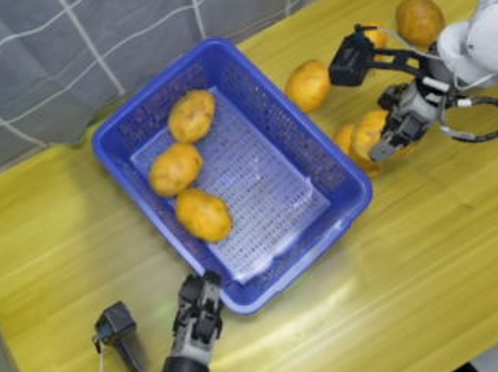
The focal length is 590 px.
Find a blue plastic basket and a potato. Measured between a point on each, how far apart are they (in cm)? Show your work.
Blue plastic basket: at (352, 196), depth ≈ 83.7 cm
Potato: at (193, 208), depth ≈ 85.6 cm
Gap across the image ≈ 22.9 cm
Depth gap = 85.6 − 83.7 = 1.9 cm
Straight-line distance = √(gap across the image² + depth gap²) = √(22.9² + 1.9²) = 23.0 cm
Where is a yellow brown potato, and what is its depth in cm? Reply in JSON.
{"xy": [411, 25], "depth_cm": 92.5}
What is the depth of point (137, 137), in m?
0.92
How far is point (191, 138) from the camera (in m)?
0.91
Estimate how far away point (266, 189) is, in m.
0.92
